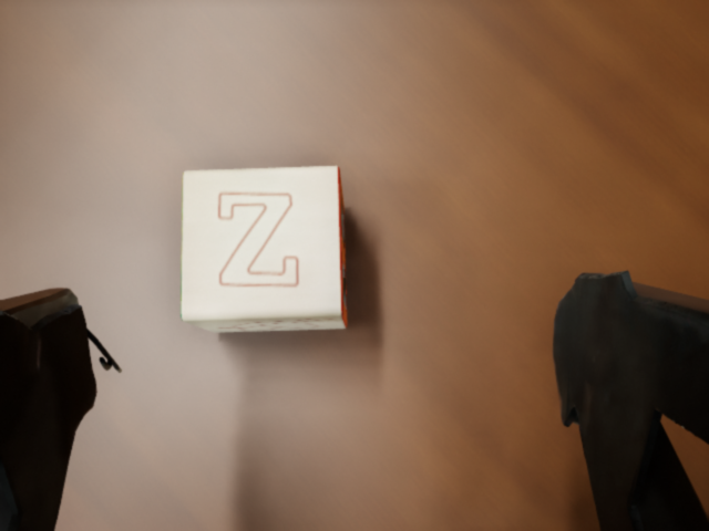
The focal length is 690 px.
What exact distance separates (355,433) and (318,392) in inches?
0.48

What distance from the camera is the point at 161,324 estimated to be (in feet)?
0.521

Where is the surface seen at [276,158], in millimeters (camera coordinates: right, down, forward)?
(-19, -25, 165)

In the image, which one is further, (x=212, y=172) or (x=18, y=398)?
(x=212, y=172)

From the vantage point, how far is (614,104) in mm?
166

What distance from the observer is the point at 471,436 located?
15.4 cm

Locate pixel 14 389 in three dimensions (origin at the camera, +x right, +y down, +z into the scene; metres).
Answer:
(-0.038, 0.014, 0.077)

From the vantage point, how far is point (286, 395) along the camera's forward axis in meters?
0.156

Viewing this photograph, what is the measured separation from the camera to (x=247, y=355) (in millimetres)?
157

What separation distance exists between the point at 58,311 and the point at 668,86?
14.6 cm

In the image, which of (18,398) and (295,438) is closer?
(18,398)

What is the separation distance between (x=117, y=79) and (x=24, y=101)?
23mm

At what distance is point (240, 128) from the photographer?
16.7 centimetres

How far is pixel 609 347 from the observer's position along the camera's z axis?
8.1 centimetres

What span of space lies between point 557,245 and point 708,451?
0.056 metres

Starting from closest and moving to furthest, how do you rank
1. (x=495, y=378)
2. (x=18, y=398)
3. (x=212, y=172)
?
(x=18, y=398)
(x=212, y=172)
(x=495, y=378)

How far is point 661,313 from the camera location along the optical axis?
2.66 inches
